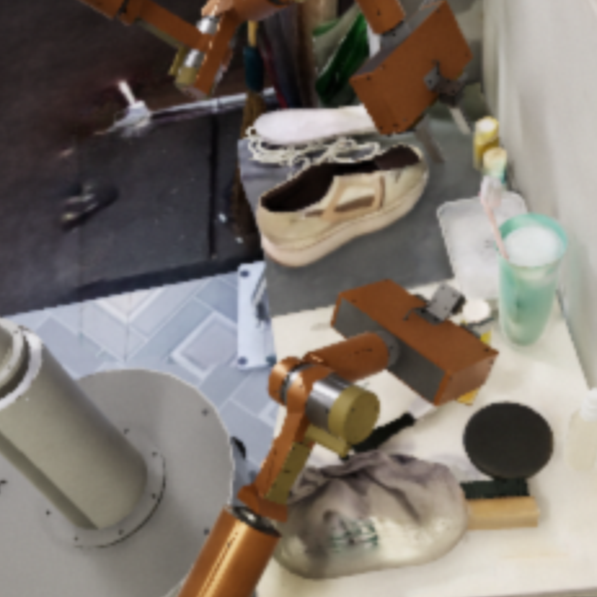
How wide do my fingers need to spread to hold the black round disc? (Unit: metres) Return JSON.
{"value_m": 0.098}
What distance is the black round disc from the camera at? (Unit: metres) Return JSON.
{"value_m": 0.856}
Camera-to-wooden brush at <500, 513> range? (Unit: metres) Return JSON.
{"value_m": 0.801}
